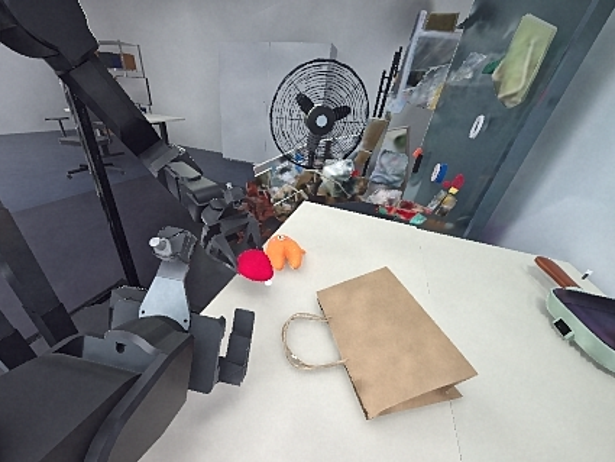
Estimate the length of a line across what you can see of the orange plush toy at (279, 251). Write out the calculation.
Physical size: about 8.9 cm
Edges: (267, 246), (300, 262)
Size in pixels = sqrt((300 - 267)^2 + (262 - 246)^2) = 37 px
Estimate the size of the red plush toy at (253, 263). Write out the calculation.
Physical size: about 6.9 cm
Edges: (237, 258), (273, 271)
Size in pixels = sqrt((273 - 237)^2 + (271 - 258)^2) = 38 px
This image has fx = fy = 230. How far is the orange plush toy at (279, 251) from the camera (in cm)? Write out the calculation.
Depth = focal length * physical size / size in pixels = 230 * 8.9 / 37 = 55.3 cm
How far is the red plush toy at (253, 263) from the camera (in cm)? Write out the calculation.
Depth = focal length * physical size / size in pixels = 230 * 6.9 / 38 = 41.8 cm
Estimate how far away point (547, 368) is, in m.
0.379
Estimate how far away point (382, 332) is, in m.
0.361
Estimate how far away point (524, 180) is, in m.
0.971
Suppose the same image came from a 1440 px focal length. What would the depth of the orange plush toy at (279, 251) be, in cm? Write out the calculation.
Depth = focal length * physical size / size in pixels = 1440 * 8.9 / 37 = 346.4 cm
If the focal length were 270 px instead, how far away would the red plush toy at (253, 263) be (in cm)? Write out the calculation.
Depth = focal length * physical size / size in pixels = 270 * 6.9 / 38 = 49.0 cm
